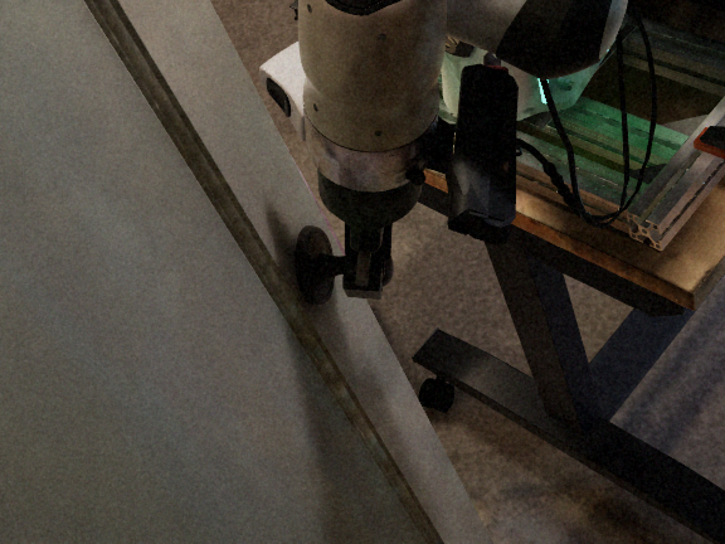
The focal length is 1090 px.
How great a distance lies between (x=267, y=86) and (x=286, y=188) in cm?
13.2

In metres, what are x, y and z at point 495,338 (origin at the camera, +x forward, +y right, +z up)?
(1.904, 0.232, -0.116)

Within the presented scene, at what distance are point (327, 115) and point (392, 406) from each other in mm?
466

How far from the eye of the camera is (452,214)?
27.98 inches

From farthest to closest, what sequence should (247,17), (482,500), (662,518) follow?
(247,17), (482,500), (662,518)

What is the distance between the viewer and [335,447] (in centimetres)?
95.7

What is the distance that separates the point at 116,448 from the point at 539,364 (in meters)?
0.961

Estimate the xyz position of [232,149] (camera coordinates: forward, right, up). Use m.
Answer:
(0.780, -0.093, 0.087)

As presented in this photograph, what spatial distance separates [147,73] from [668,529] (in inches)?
46.94

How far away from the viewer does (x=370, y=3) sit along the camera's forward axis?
58.3cm

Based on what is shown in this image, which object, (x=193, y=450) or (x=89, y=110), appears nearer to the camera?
(x=89, y=110)

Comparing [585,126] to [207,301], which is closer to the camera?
[207,301]

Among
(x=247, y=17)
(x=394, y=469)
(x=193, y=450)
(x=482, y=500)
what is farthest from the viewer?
(x=247, y=17)

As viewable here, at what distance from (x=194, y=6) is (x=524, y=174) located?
0.500 metres

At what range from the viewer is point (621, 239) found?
3.505 ft

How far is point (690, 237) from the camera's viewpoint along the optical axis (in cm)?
104.4

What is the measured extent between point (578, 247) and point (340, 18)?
1.853 ft

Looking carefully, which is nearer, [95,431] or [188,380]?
[95,431]

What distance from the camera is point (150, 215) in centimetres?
69.0

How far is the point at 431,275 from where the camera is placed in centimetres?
203.8

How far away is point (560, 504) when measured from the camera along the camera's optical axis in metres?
1.674

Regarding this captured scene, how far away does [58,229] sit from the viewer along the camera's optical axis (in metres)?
0.597

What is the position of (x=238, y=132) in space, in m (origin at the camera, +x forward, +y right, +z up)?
(0.793, -0.089, 0.100)
